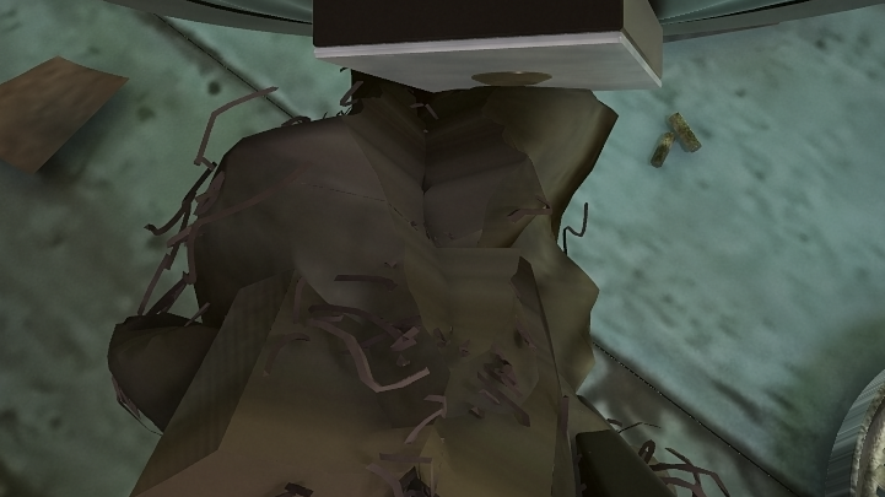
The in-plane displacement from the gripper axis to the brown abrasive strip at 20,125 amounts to 14.1 cm left and 4.9 cm down.
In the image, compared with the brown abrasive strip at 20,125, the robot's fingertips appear lower.
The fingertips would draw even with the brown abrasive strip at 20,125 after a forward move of 19.5 cm.
